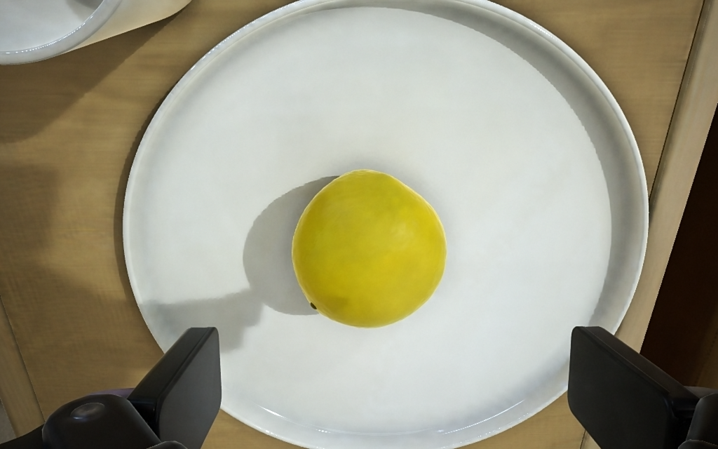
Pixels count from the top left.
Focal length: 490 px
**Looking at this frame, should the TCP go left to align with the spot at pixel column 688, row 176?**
nope

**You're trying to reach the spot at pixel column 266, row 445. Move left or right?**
left

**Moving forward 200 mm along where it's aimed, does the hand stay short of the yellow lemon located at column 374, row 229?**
nope

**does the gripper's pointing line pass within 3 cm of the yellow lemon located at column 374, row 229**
yep

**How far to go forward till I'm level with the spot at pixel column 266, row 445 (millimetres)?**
~178 mm

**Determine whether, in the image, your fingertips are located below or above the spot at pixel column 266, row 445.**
above

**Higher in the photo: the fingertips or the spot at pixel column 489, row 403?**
the fingertips

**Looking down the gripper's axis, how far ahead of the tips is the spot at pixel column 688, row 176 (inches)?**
~4.9 in

